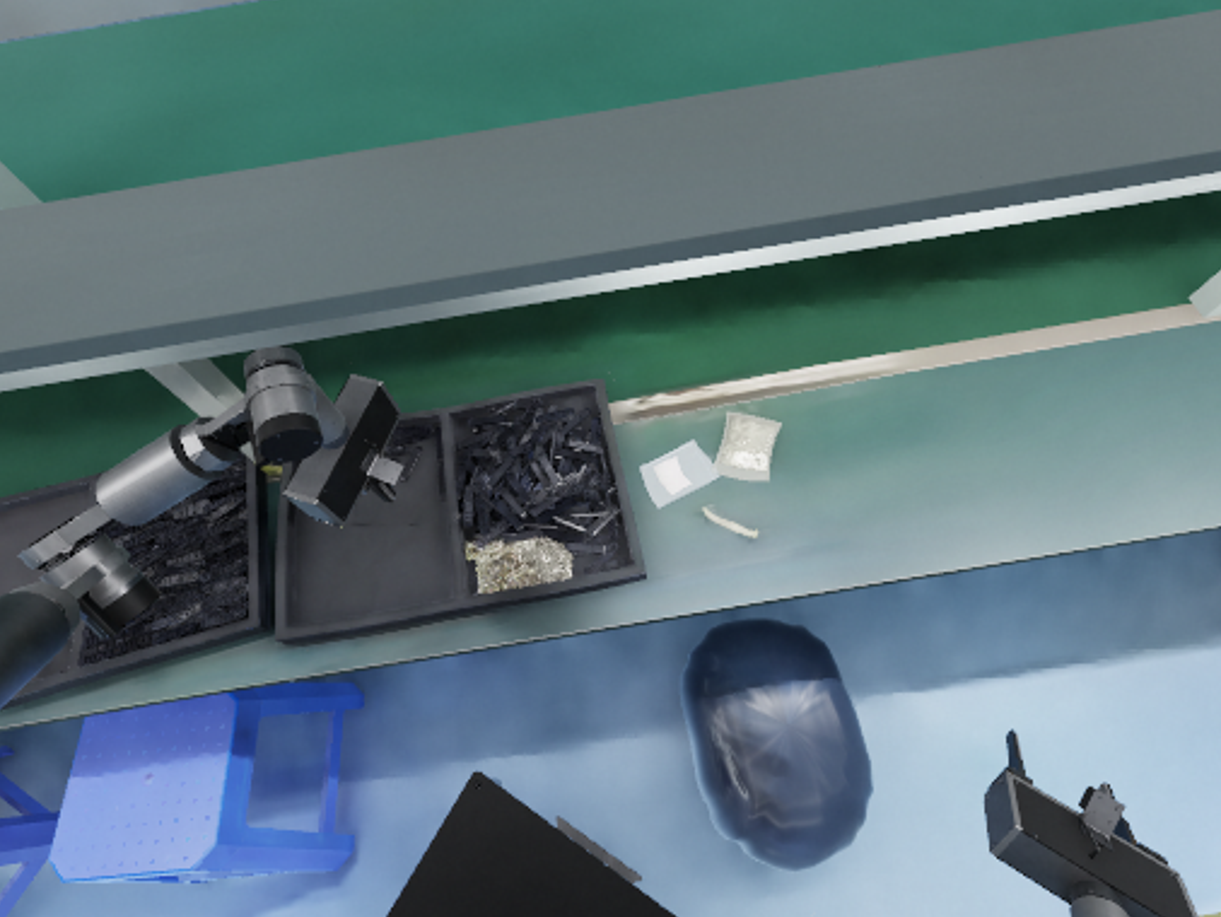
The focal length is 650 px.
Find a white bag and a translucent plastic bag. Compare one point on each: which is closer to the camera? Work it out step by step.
White bag: at (688, 459), depth ≈ 94.7 cm
Translucent plastic bag: at (763, 758), depth ≈ 118.8 cm
Comparison: 94.7 < 118.8
Answer: white bag
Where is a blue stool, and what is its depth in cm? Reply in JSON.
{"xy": [138, 761], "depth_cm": 110.5}
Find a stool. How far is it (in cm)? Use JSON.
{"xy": [22, 836], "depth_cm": 132.2}
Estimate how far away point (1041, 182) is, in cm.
30.0
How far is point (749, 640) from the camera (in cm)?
131.5
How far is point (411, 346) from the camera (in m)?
1.086
